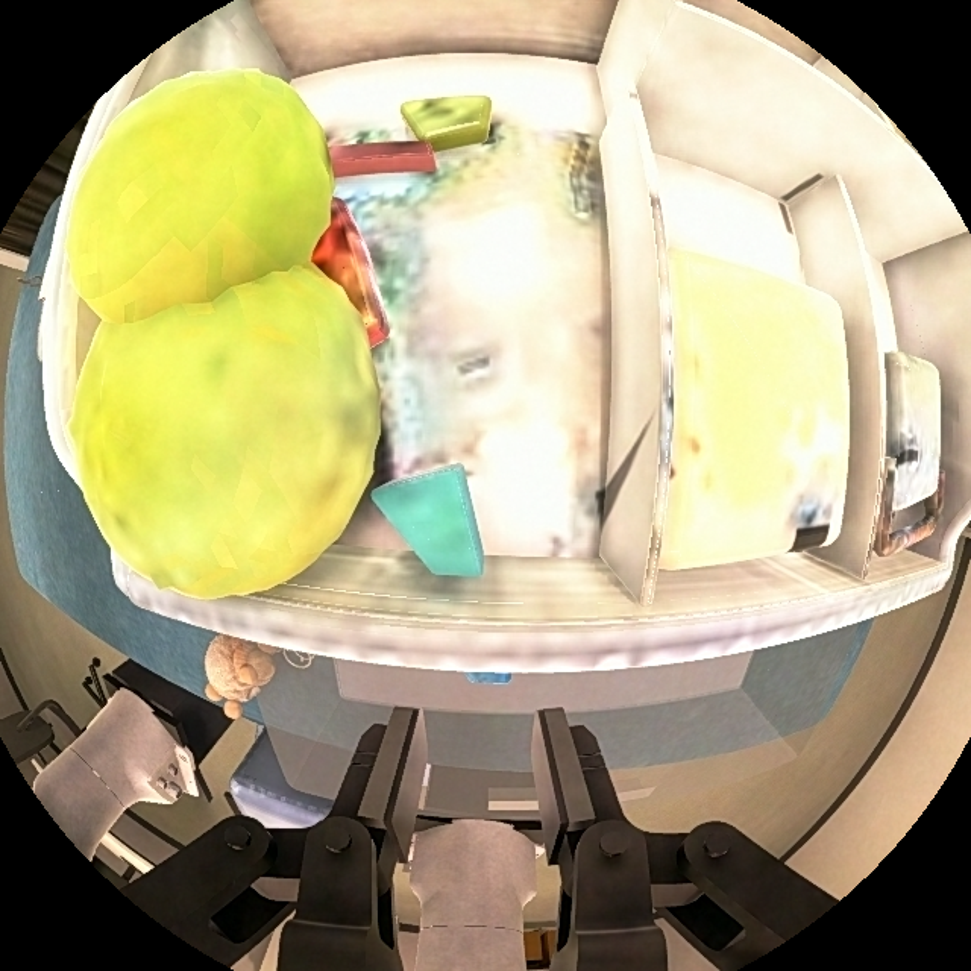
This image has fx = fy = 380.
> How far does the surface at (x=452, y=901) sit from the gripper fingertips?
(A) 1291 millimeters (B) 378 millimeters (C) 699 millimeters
B
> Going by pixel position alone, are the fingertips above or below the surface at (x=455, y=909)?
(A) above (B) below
A
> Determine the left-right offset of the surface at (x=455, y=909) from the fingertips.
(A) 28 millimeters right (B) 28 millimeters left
B
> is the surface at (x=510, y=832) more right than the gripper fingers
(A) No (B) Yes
B
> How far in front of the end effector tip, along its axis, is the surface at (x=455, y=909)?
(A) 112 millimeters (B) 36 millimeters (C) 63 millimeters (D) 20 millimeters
C
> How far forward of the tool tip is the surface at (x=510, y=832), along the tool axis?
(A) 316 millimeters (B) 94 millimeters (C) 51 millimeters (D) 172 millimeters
D
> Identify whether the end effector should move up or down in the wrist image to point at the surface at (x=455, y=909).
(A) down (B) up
A
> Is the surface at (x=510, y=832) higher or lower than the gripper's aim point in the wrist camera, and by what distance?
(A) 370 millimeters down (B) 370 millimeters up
A
